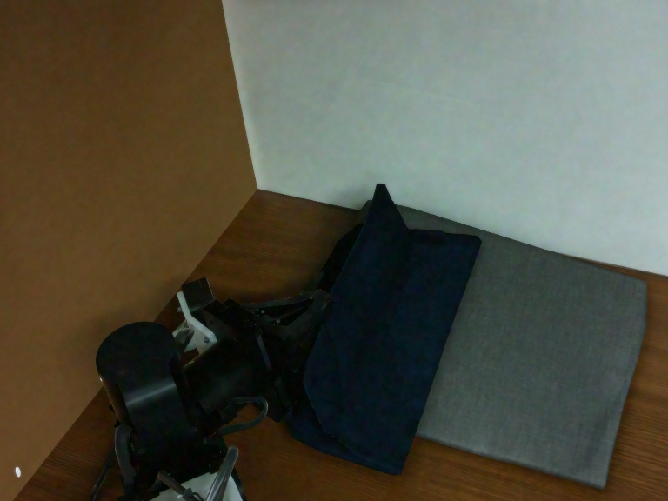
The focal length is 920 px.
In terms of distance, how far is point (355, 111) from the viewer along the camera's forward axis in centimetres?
91.8

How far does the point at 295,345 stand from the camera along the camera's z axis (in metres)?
0.744

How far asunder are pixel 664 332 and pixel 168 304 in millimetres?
477

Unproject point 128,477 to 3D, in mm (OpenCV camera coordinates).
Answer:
(-149, 164, 663)

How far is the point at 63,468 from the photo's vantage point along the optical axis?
2.581 feet

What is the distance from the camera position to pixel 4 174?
2.214 ft

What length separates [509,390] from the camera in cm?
79.0

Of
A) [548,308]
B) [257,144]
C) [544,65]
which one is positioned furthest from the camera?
[257,144]

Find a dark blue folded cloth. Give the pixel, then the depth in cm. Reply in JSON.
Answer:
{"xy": [369, 308], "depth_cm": 84.7}

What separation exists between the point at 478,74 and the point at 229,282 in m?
0.326

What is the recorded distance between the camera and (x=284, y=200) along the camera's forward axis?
1.032 meters

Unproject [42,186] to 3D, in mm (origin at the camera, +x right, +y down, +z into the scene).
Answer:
(-228, -50, 716)

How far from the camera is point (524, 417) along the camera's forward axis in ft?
2.520

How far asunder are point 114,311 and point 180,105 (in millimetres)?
204

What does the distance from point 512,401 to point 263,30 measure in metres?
0.427

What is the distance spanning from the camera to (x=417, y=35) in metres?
0.830

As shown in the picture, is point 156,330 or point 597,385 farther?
point 597,385

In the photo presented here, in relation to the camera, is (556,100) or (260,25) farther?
(260,25)
